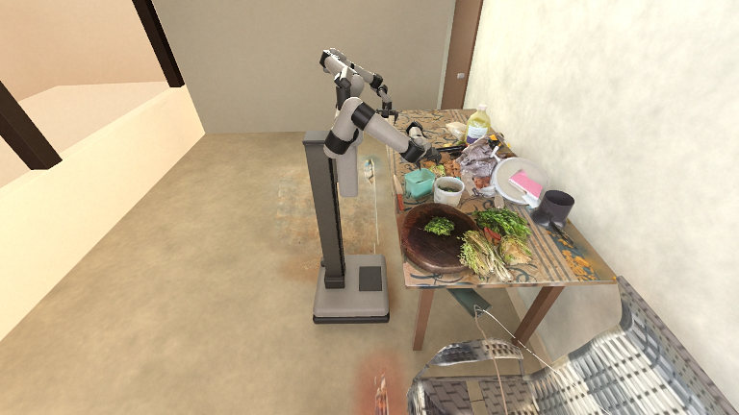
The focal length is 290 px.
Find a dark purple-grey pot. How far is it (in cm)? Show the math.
Position in the image: (563, 204)
Opposite edges: (545, 227), (559, 191)
Size in pixels = √((559 - 545)² + (227 - 191)²) = 39 px
Physical size ≈ 19.0 cm
Distance from the camera = focal length · physical size / size in pixels = 290 · 19.0 / 39 = 141.3 cm
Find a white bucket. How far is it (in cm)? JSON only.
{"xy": [441, 198], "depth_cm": 146.3}
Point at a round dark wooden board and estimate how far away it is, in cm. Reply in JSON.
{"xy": [412, 238], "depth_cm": 125.4}
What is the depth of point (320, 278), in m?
1.936
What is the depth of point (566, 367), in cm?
112.7
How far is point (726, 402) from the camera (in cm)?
69.5
